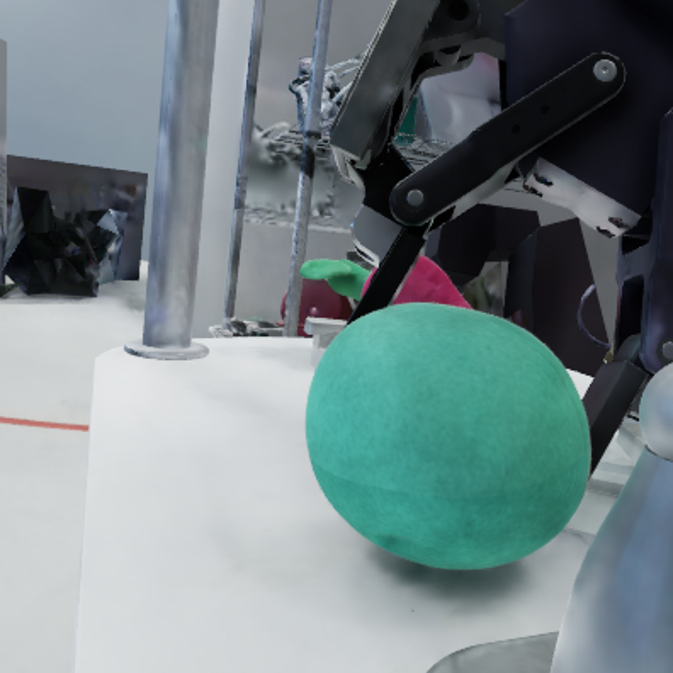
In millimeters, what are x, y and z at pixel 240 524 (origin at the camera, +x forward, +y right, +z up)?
(188, -24, -48)

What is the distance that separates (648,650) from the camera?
7.7cm

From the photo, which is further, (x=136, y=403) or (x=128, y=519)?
(x=136, y=403)

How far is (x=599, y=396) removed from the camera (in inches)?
6.80

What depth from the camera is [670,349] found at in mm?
162

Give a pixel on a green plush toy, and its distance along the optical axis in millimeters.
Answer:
(495,430), 140 millimeters

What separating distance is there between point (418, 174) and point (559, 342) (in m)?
1.557

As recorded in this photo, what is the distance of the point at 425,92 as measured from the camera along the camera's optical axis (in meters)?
1.356

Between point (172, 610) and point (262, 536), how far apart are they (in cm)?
3.8

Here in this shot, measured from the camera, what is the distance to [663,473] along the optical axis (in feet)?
0.265

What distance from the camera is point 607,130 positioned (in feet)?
0.556

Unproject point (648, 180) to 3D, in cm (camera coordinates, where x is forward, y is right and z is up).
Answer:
(16.8, 8.1, 4.0)

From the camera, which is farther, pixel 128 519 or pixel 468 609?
pixel 128 519

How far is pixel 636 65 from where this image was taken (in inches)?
6.66

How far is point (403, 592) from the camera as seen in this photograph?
0.159 metres

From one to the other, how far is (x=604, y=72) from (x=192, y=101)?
256 mm

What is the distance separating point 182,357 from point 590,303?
1.454 meters

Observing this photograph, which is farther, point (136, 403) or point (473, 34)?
point (136, 403)
